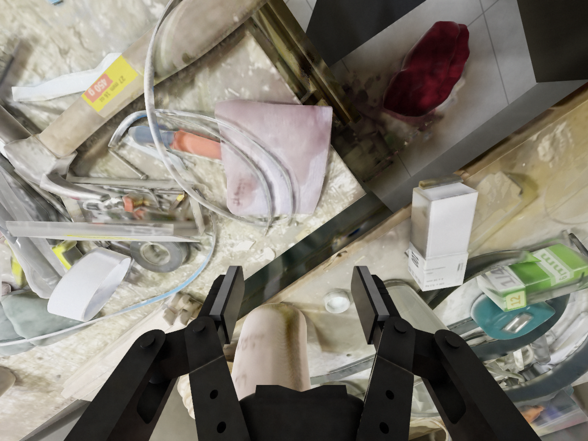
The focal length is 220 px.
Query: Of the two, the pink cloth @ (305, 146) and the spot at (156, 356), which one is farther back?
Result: The pink cloth @ (305, 146)
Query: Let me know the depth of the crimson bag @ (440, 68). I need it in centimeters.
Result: 76.1cm
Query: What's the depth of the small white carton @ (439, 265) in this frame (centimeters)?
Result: 20.2cm
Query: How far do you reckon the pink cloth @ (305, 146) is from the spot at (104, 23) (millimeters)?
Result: 206mm
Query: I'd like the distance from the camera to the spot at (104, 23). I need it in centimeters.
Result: 18.9cm
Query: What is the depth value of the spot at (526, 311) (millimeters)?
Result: 242mm
